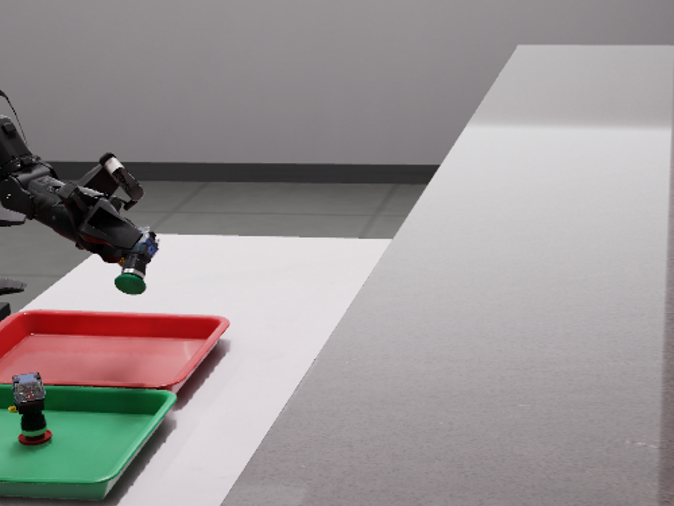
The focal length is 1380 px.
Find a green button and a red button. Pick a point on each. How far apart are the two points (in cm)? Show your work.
Green button: at (146, 247), depth ≈ 164.1 cm
Red button: at (27, 404), depth ≈ 154.9 cm
Difference in the image plane ≈ 21.2 cm
Depth difference = 164.1 − 154.9 = 9.2 cm
Distance = √(difference in the image plane² + depth difference²) = √(21.2² + 9.2²) = 23.1 cm
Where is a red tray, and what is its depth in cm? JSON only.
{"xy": [132, 354], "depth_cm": 183.1}
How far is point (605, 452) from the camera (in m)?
1.292
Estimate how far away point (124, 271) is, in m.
1.622
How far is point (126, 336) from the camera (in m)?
1.892
